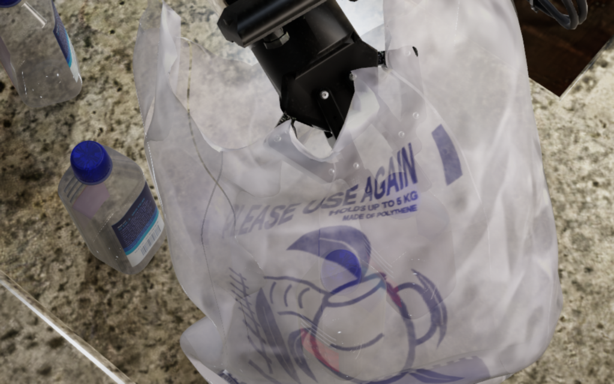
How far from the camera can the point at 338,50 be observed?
1.04 metres

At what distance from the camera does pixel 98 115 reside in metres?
1.33

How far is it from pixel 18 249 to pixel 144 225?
146 mm

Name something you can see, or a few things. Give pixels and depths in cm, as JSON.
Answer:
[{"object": "empty water bottle", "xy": [113, 233], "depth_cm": 116.7}]

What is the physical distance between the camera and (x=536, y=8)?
1.00 meters

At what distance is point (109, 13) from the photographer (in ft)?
4.51

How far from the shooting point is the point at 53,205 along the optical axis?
129.5 cm

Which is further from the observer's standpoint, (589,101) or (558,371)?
(589,101)

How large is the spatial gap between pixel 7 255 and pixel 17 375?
7.68 inches

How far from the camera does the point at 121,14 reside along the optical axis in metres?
1.37

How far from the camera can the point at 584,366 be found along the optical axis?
119.9cm

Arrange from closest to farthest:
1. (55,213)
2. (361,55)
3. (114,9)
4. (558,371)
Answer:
1. (361,55)
2. (558,371)
3. (55,213)
4. (114,9)

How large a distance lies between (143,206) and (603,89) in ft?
1.46

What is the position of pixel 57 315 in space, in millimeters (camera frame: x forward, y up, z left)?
(1251, -110, 223)

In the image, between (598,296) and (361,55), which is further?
(598,296)

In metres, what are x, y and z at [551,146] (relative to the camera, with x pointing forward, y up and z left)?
(1.285, 0.042, -0.225)

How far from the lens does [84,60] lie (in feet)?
4.45

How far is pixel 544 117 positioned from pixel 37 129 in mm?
477
